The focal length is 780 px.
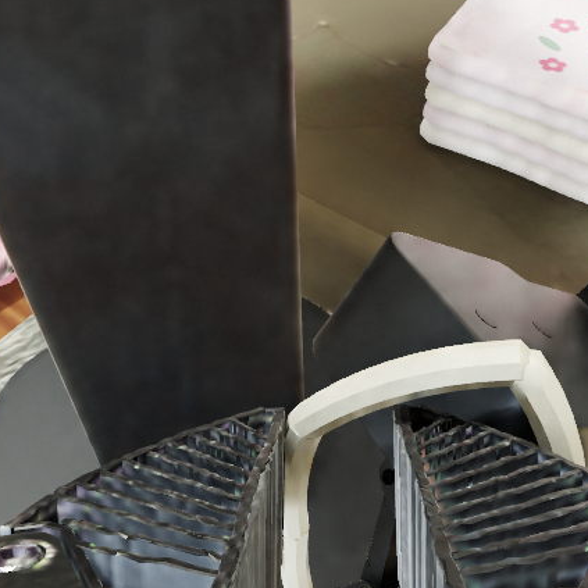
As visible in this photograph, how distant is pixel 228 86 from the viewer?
34.5cm

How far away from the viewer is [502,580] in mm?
72

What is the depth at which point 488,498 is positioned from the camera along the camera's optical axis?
0.09 metres

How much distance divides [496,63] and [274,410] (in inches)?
29.57

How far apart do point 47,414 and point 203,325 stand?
38.2 centimetres

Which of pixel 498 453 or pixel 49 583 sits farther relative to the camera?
pixel 498 453

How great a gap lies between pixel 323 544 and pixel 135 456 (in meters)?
0.61

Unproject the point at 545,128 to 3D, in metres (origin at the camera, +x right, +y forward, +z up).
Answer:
(0.264, 0.806, 0.174)

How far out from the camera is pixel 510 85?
79.1cm

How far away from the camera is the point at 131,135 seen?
1.131 ft

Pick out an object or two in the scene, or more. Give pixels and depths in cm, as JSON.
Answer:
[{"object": "folded cloth", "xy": [533, 148], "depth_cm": 82.9}, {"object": "bent tube", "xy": [363, 392], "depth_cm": 10.8}]

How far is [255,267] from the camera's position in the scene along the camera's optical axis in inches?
17.14

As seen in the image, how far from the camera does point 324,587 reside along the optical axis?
0.65 m

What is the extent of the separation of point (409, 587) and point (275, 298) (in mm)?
361

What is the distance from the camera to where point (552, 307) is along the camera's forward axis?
161mm

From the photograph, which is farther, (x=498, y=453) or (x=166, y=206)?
(x=166, y=206)

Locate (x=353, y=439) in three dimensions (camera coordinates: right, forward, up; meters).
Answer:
(0.057, 0.743, -0.139)

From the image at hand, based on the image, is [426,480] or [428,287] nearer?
[426,480]
